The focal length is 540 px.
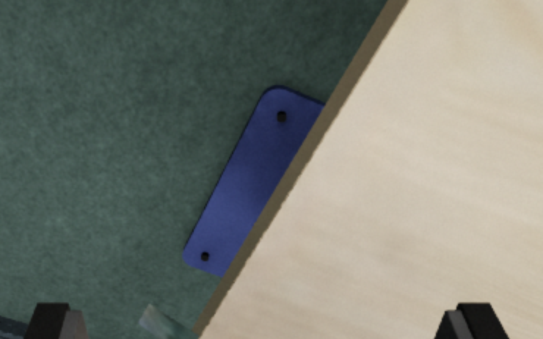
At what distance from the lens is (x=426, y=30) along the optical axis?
0.177 meters

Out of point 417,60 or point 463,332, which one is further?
point 417,60

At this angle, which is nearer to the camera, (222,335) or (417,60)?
(417,60)

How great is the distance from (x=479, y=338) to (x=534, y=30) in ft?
0.359

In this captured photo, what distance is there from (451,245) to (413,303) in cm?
3.6

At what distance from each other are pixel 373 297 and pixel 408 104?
0.311 ft

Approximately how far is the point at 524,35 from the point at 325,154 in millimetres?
74

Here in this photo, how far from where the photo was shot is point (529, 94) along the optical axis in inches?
7.45

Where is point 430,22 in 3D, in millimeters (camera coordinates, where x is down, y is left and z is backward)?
(-46, -49, -175)

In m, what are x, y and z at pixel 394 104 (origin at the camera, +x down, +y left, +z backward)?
(-0.022, -0.042, -0.191)

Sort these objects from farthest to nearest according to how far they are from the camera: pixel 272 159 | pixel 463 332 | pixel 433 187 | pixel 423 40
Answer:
pixel 272 159
pixel 433 187
pixel 423 40
pixel 463 332

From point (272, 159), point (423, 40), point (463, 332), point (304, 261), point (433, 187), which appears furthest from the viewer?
point (272, 159)

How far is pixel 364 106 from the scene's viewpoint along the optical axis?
19.1cm

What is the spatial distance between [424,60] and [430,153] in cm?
3.6

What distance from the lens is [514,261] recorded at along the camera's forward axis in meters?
0.231

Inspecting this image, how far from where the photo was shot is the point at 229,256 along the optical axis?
3.399 feet

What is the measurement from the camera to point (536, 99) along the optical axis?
190mm

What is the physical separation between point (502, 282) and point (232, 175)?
2.346ft

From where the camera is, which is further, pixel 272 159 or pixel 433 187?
pixel 272 159

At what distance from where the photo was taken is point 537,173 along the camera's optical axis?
0.678ft

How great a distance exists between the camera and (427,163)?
8.04 inches

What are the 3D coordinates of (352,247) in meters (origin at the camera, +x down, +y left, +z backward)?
(0.033, -0.034, -0.227)

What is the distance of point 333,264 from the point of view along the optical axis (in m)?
0.232
